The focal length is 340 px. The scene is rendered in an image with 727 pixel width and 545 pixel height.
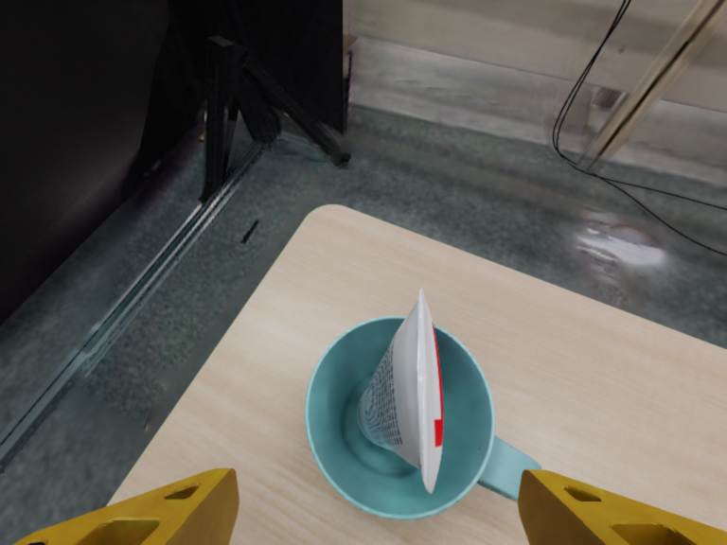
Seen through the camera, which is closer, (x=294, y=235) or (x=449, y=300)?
(x=449, y=300)

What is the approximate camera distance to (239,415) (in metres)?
0.250

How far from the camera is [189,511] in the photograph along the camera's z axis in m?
0.065

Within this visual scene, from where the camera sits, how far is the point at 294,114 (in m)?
1.160

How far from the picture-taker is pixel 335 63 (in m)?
1.037

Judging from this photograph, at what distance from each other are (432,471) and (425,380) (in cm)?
2.6

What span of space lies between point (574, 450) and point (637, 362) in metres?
0.089

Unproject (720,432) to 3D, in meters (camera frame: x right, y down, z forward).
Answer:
(0.252, 0.113, 0.236)

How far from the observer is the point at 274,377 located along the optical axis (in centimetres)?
26.2

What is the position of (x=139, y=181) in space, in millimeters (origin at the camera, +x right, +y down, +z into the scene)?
(-791, -323, 1186)

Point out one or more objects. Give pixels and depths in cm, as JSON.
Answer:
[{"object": "white toothpaste tube", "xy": [410, 407], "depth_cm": 11.4}]

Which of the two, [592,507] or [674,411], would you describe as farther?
[674,411]

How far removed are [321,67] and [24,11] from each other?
2.394 feet

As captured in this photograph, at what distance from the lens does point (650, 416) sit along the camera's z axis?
24.2 centimetres

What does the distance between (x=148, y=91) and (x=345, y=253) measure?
125.7cm

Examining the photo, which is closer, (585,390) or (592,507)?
(592,507)

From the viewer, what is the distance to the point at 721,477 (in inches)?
8.83

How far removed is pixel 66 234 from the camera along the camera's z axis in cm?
102.2
